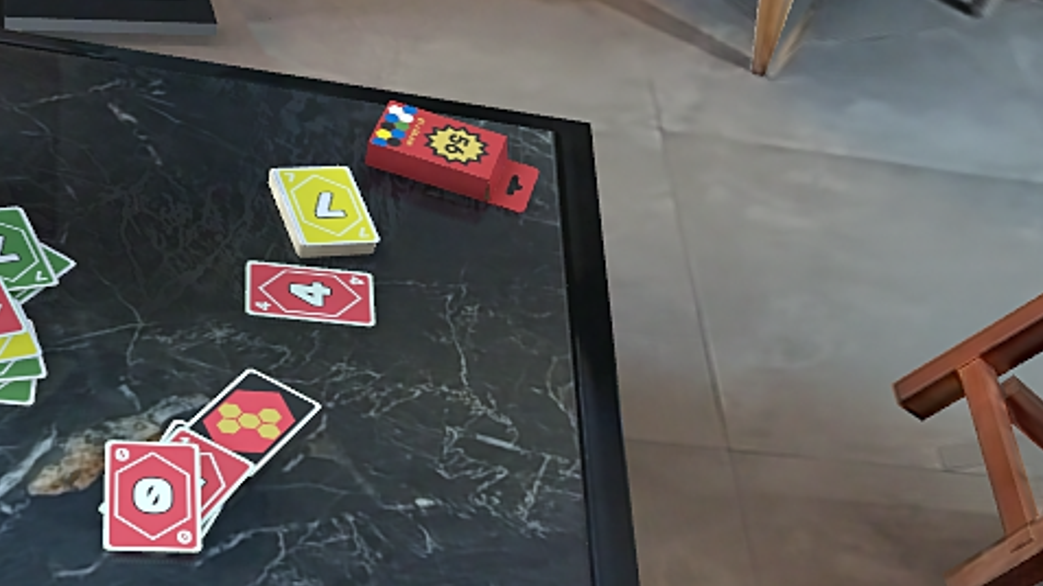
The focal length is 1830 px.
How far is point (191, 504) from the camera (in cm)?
108.7
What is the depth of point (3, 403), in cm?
111.6
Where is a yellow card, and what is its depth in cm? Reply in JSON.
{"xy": [322, 197], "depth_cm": 130.2}
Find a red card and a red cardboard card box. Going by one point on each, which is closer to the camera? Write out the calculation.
Red card: pixel (274, 298), depth ≈ 123.3 cm
Red cardboard card box: pixel (451, 143), depth ≈ 136.4 cm
Comparison: 123.3 < 136.4
Answer: red card
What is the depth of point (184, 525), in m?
1.075
